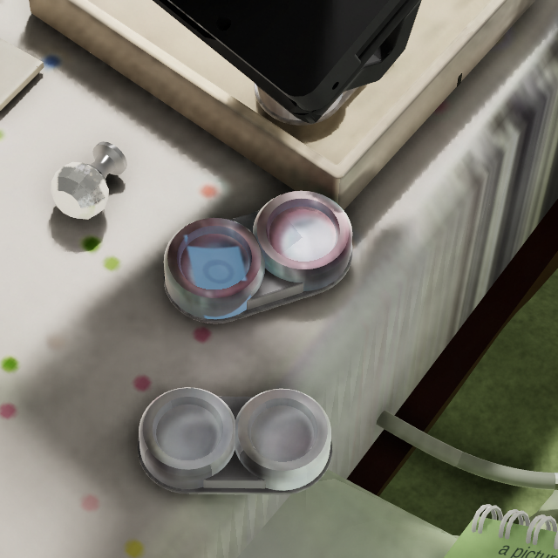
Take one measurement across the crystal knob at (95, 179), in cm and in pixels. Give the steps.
Real size ~ 2.7 cm
Endpoints: (56, 205), (126, 160)
Size in pixels = sqrt((126 - 56)**2 + (205 - 160)**2) = 83 px
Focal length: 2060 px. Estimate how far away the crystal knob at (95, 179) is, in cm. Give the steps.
Depth = focal length * real size / size in pixels = 2060 * 2.7 / 83 = 67.0 cm
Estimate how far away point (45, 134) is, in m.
0.660
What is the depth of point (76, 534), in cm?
59.1
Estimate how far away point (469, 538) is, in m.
0.672
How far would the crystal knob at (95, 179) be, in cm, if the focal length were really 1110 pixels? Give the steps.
Depth = focal length * real size / size in pixels = 1110 * 2.7 / 83 = 36.1 cm
